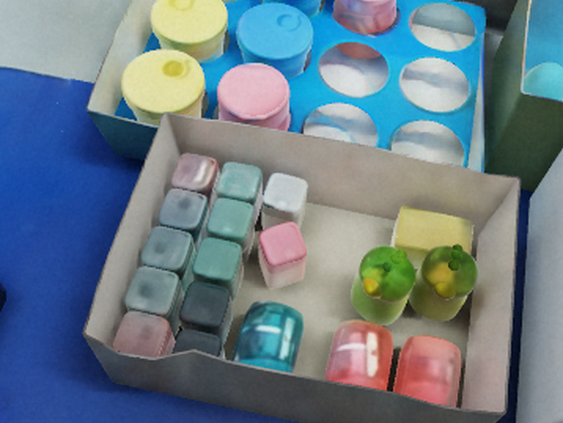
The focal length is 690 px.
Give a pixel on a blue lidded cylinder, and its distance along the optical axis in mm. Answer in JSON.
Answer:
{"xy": [269, 22], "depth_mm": 434}

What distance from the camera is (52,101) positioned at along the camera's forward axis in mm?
469

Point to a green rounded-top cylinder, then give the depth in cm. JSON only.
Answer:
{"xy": [456, 280], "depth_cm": 35.3}

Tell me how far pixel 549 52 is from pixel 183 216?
27.7 cm

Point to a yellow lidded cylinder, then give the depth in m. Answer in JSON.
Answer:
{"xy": [189, 18], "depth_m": 0.434}

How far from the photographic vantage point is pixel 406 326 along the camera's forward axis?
396mm

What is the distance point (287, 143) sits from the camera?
0.38 m

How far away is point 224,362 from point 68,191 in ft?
0.59

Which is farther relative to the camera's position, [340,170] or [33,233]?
[33,233]

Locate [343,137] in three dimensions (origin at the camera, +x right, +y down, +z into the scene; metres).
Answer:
(0.042, -0.049, 0.454)

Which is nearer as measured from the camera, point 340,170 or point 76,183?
point 340,170

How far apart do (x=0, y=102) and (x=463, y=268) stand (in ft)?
1.04

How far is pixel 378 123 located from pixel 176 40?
135 millimetres

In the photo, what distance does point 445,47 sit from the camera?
496mm

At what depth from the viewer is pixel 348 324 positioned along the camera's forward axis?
367 millimetres

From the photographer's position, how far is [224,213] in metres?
0.39

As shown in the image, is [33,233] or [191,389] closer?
[191,389]

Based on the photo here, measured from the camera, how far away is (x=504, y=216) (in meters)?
0.38

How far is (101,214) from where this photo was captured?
431mm

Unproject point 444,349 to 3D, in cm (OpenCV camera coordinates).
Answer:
(8.5, 7.2, 35.8)
